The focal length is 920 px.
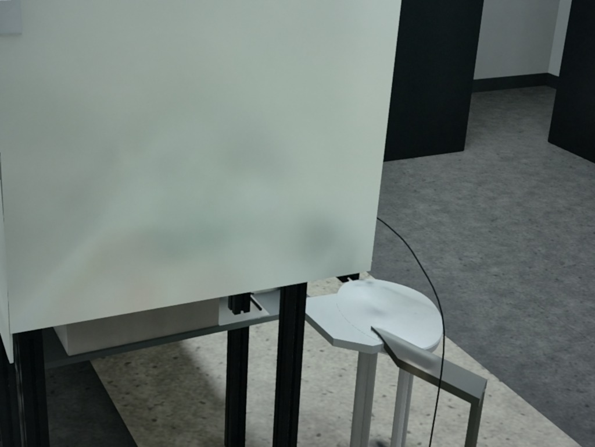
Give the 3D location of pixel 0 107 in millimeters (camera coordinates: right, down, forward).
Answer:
(-447, -173, 1385)

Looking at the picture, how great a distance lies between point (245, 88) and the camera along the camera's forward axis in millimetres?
1568

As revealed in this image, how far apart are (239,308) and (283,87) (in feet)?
2.295

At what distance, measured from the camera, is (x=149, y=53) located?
146.3 cm

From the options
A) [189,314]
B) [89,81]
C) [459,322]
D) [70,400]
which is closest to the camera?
[89,81]

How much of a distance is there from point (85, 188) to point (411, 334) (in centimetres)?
81.4

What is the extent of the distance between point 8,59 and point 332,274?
753 millimetres

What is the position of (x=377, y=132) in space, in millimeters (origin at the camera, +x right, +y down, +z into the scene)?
(152, -170, 1736)

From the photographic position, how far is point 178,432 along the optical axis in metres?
2.369

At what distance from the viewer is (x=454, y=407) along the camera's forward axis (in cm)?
253.4

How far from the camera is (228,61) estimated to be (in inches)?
60.39

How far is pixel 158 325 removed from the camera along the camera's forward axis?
2022mm

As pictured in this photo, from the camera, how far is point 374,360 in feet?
7.212

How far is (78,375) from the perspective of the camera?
2.585 meters

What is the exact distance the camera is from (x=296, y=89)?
63.62 inches

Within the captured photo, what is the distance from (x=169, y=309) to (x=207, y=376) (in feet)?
2.090

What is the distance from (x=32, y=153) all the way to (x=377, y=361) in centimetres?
154.1

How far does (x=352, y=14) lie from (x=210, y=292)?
22.03 inches

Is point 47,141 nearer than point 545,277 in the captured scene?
Yes

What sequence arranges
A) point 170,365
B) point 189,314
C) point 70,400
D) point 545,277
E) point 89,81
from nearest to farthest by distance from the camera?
point 89,81 → point 189,314 → point 70,400 → point 170,365 → point 545,277

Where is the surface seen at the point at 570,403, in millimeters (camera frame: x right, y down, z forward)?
(767, 505, 2586)

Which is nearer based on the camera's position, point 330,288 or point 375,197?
point 375,197

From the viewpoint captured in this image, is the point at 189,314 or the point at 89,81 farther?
the point at 189,314
